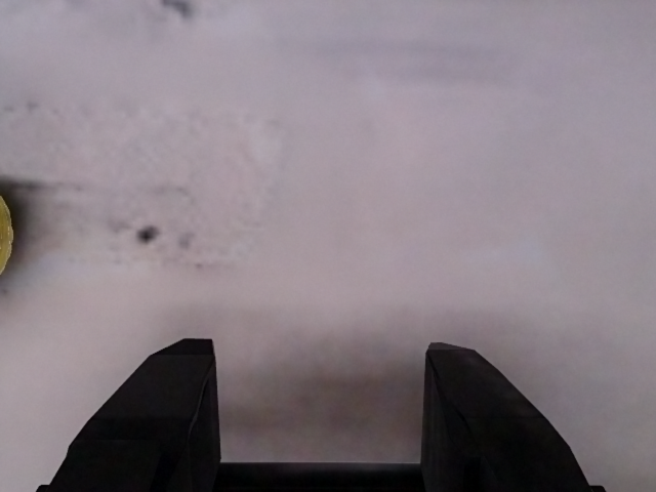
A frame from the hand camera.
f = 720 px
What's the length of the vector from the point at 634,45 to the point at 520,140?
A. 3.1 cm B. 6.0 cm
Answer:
A
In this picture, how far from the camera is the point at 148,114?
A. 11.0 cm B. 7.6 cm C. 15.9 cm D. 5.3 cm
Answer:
C
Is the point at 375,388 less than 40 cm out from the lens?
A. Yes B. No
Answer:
A
